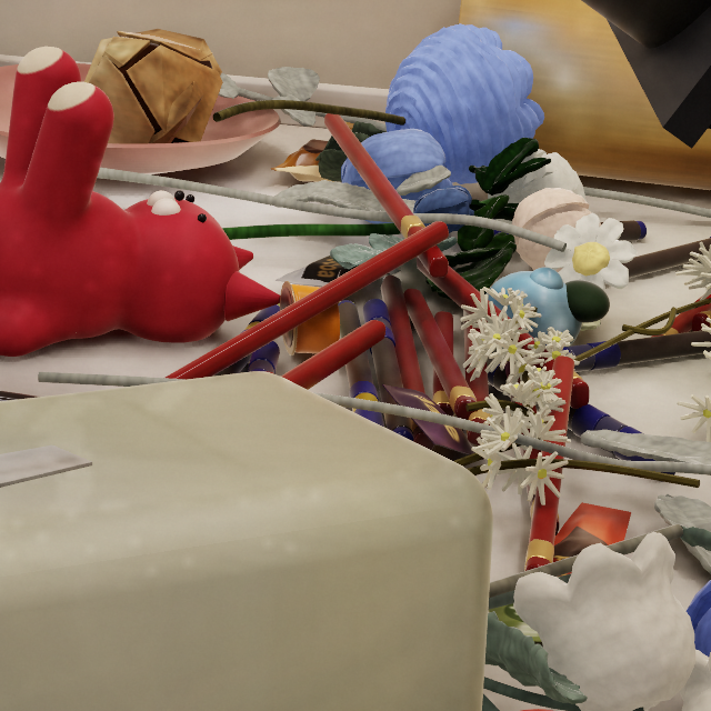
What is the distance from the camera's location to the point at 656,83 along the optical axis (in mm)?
416

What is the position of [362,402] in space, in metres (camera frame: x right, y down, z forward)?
(0.002, 0.014, 0.751)

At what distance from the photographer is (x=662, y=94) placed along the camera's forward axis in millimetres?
407

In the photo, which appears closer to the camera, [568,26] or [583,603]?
[583,603]

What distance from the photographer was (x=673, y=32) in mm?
424

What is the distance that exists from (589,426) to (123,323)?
172 mm

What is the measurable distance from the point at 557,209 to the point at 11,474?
0.616 m

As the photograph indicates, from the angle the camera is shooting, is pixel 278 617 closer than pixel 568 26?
Yes

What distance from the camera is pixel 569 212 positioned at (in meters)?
0.992

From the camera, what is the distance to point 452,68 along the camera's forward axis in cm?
107.3

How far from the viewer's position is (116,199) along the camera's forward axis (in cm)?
107.2

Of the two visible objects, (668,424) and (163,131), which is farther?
(163,131)

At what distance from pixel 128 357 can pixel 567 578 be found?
0.921ft

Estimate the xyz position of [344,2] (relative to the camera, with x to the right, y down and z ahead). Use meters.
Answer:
(-0.005, -0.172, 1.228)

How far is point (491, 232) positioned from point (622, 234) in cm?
10.3

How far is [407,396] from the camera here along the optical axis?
806mm

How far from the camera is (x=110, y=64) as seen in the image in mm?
1096
